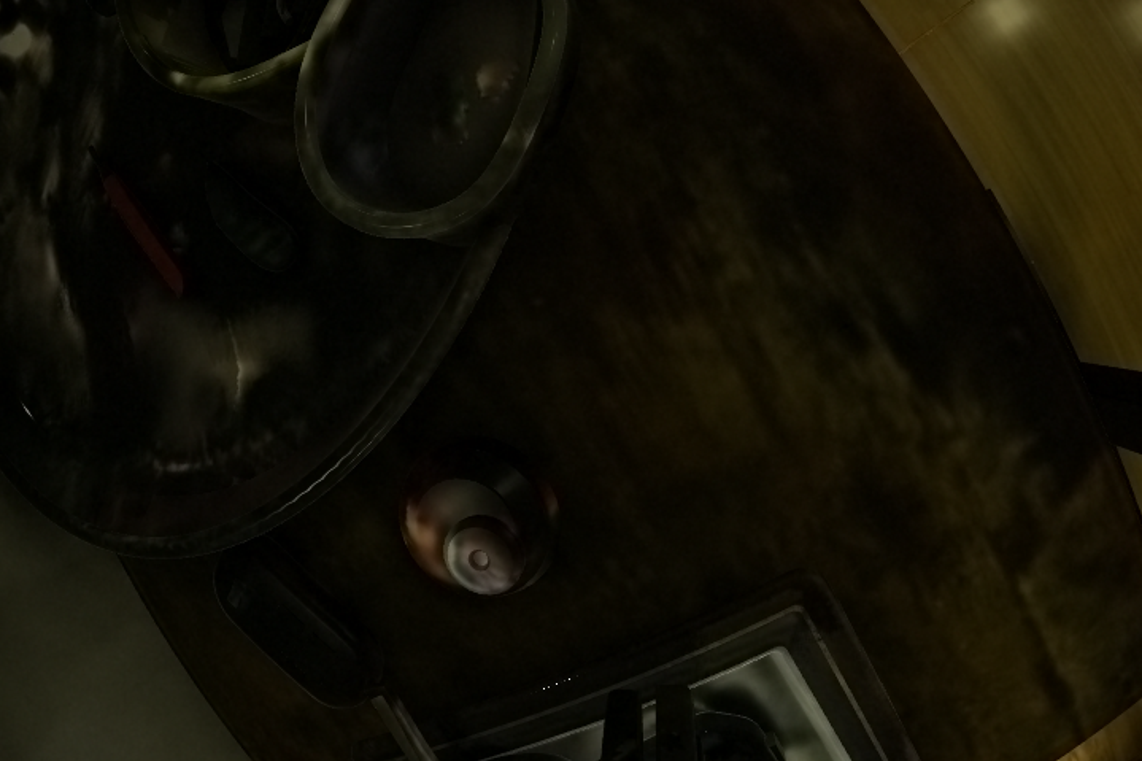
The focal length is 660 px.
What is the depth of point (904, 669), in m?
0.18
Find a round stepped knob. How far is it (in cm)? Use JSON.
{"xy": [502, 510], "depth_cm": 16.2}
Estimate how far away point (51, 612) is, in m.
0.15
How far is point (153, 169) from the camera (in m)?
0.18
